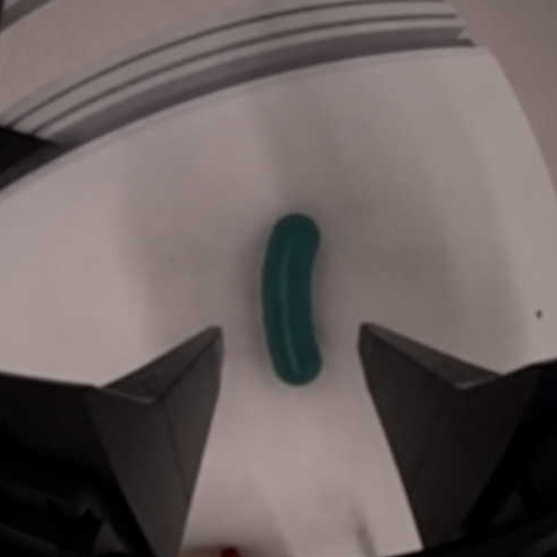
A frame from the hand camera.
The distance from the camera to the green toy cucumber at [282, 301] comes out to 13.3cm.
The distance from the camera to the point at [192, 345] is 8.6cm.
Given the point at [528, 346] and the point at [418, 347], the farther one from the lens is the point at [528, 346].
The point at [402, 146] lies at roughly 15.8cm from the camera.
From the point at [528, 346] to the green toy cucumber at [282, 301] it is 15.4cm.
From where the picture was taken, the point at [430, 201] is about 15.9cm away.
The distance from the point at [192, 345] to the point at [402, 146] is 14.2cm.
